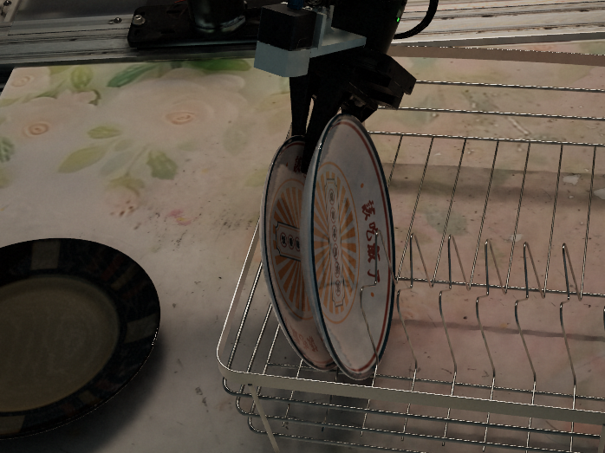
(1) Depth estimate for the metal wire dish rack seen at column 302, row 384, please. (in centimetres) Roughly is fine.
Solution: Roughly 82cm.
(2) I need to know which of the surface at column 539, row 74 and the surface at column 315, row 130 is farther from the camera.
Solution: The surface at column 539, row 74.
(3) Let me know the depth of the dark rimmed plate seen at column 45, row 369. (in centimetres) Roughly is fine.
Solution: Roughly 99cm.
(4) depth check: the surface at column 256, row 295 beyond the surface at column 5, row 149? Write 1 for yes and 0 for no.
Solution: 0
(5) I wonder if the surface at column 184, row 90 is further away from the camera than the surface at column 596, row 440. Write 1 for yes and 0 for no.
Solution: 1
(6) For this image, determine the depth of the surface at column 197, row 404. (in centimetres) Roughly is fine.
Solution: Roughly 96cm.
